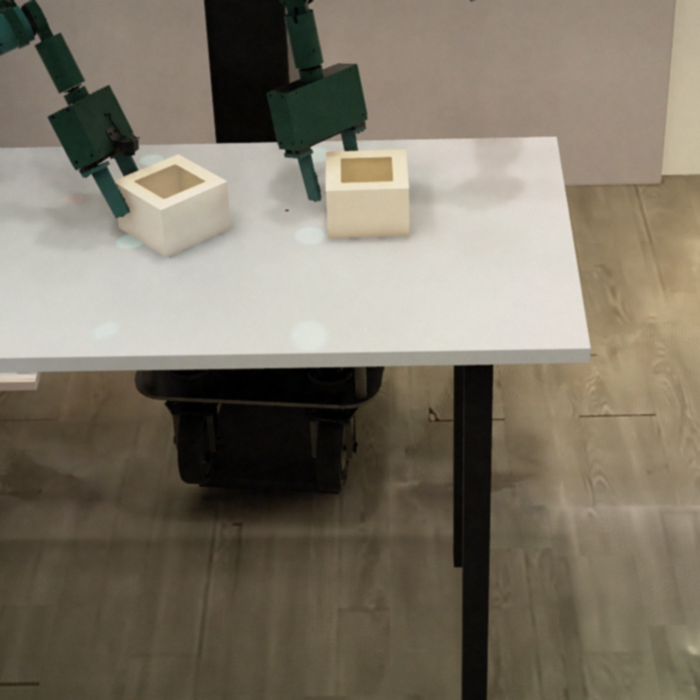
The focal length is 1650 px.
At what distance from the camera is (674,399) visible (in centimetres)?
346.6

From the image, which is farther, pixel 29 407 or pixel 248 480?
pixel 29 407

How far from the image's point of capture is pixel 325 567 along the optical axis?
3.072 m

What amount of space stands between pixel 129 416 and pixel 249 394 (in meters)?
0.517

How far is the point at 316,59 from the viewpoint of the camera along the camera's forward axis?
242.8 cm

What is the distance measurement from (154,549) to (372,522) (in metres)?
0.419

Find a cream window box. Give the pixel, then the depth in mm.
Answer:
(169,213), 2385 mm

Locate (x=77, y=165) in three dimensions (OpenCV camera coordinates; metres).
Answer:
(-0.396, -0.268, 2.392)

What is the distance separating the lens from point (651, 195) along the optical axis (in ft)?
13.717

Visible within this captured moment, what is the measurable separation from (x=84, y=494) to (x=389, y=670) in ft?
2.551

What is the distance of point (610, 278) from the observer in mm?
3865

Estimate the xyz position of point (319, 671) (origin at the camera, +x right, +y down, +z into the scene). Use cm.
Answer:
(-5.3, 55.6, 285.4)

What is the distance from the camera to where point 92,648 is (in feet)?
9.573

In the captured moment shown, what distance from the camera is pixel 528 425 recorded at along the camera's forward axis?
341.0cm

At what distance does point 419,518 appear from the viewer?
3179 millimetres

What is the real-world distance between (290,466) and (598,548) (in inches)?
24.85

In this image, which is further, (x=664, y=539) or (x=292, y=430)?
(x=292, y=430)
